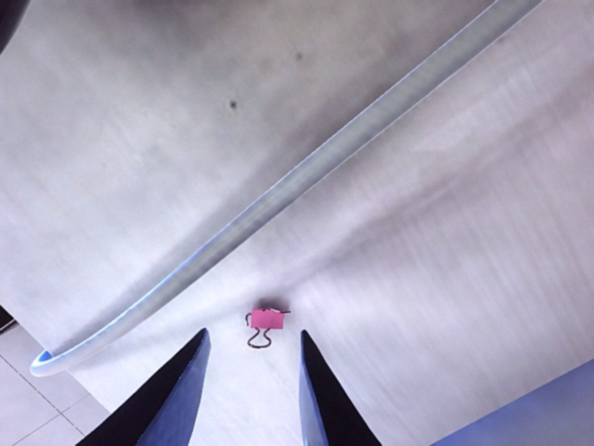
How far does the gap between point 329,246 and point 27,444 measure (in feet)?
5.60

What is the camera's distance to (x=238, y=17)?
106 mm

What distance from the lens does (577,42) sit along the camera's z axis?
0.11 m

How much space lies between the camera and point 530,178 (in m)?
0.12

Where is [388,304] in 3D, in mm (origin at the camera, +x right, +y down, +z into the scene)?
(45, 40, 131)

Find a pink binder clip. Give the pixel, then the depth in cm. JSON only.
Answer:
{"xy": [272, 317], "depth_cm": 12.5}

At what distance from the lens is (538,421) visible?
13.4 centimetres

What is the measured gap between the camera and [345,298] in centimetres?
13.1

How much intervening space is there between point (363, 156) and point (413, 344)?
9.8 cm

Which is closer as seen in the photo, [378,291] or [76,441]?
[378,291]

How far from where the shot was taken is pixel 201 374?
92 mm

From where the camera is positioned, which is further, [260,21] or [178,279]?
[260,21]

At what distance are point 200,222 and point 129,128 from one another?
0.05 meters

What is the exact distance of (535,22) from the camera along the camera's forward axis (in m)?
0.11

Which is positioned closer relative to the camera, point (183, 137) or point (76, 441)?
point (183, 137)

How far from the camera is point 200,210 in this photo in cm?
12.2

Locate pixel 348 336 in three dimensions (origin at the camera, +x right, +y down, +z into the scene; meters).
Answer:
(0.026, 0.058, 0.135)

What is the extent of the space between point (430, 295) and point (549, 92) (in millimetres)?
101
